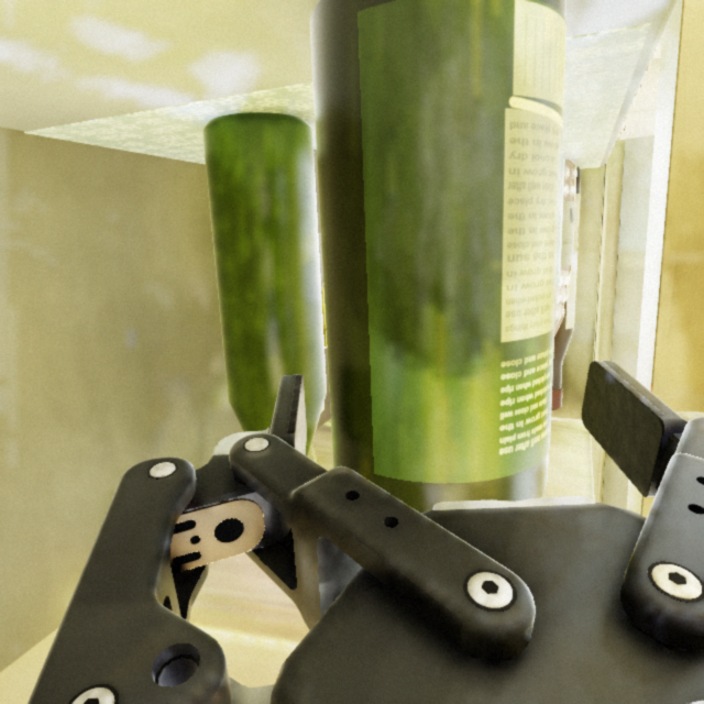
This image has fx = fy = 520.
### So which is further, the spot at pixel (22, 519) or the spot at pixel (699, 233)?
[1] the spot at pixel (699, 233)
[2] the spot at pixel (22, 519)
2

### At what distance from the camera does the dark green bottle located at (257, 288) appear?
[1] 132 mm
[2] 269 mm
2

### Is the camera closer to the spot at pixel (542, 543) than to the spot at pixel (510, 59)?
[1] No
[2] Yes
2

